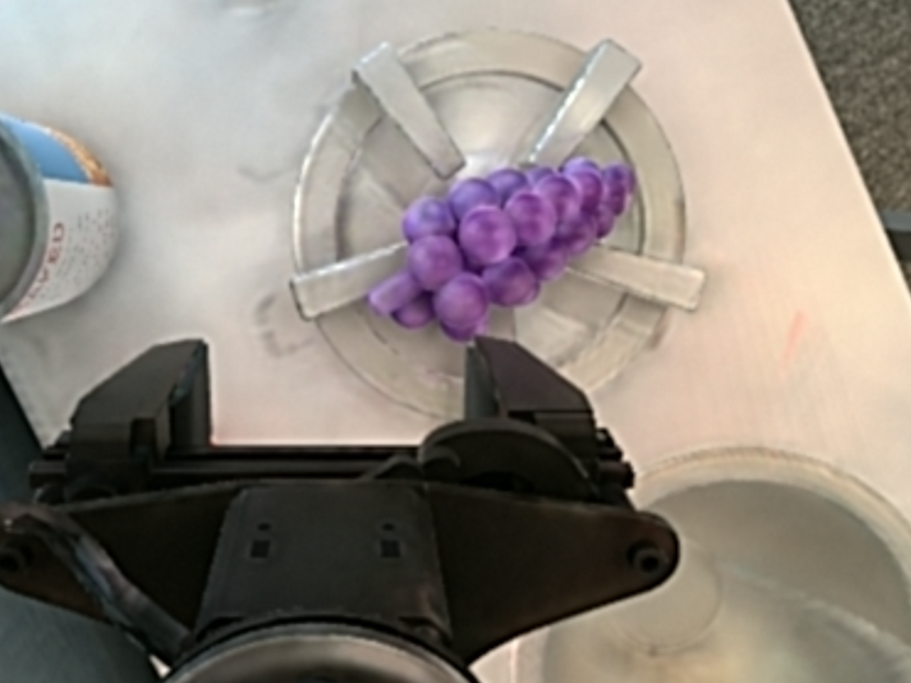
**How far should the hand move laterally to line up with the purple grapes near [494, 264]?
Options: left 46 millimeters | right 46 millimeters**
right 46 millimeters

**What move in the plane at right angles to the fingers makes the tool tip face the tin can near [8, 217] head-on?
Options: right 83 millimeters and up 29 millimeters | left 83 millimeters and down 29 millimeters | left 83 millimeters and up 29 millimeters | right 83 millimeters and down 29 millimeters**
left 83 millimeters and up 29 millimeters

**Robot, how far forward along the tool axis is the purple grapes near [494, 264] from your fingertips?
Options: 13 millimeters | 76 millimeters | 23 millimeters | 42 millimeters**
76 millimeters

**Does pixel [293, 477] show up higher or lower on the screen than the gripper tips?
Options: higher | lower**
lower

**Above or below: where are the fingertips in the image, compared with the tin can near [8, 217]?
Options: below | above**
below

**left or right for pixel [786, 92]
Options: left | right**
right

